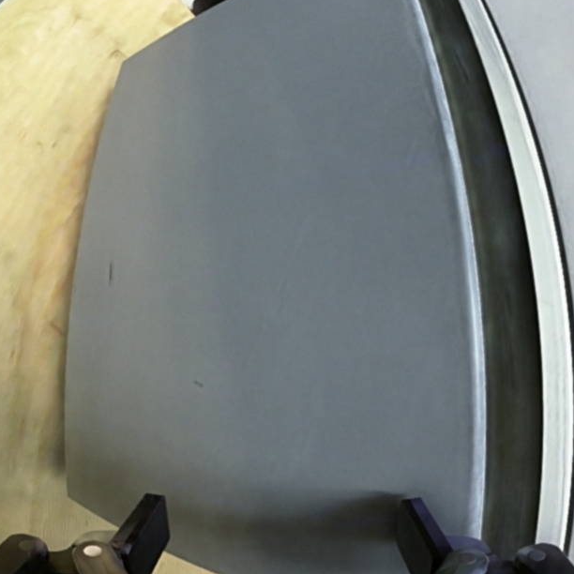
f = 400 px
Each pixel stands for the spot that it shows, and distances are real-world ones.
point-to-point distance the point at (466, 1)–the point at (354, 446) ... 21.5 cm
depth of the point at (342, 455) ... 14.8 cm
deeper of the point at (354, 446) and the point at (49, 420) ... The point at (49, 420)
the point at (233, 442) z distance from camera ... 17.4 cm
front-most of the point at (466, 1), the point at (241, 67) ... The point at (466, 1)
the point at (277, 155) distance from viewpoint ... 18.9 cm
